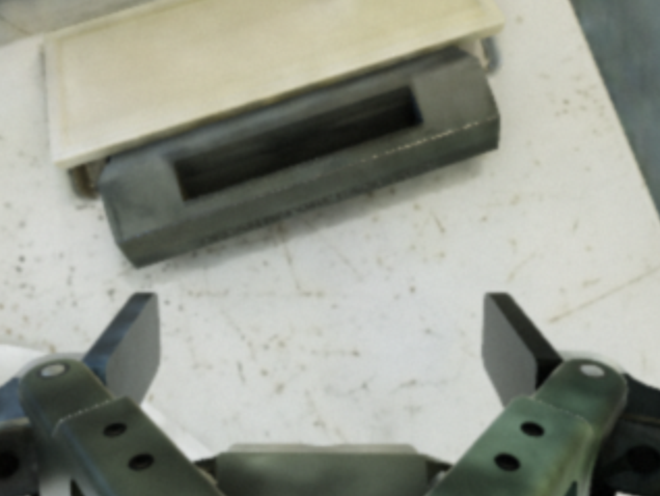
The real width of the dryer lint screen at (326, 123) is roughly 53mm.
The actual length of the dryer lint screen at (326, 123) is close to 178mm.
